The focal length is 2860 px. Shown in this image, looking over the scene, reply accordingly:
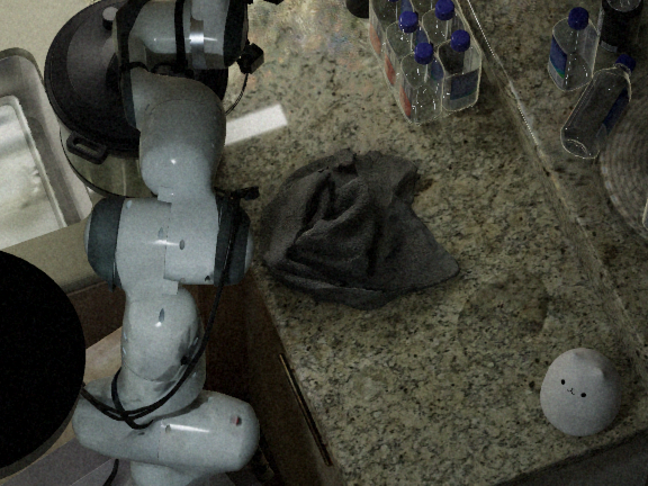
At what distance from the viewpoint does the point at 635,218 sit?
14.333 feet

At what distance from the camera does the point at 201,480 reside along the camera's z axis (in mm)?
3921

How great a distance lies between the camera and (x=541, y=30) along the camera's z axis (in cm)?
452.9

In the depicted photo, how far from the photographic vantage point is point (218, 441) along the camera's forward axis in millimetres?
3831

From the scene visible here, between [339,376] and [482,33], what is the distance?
0.602 m

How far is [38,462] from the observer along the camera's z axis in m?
4.247

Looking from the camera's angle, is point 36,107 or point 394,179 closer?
point 394,179

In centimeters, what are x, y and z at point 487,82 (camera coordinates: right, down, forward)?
(26.4, -25.9, 462.0)

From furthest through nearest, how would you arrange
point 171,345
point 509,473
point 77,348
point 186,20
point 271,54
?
1. point 271,54
2. point 509,473
3. point 186,20
4. point 171,345
5. point 77,348

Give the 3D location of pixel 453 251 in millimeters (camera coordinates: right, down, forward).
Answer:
(203, 13, 4477)

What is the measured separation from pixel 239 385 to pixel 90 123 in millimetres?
930

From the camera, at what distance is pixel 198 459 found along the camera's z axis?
3843 mm

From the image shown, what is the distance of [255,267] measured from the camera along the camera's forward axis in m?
4.466

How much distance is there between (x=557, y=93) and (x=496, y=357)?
16.89 inches

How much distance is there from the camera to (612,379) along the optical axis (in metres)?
4.244

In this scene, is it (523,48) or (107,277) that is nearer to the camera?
(107,277)

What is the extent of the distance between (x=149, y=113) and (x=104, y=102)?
2.001 feet
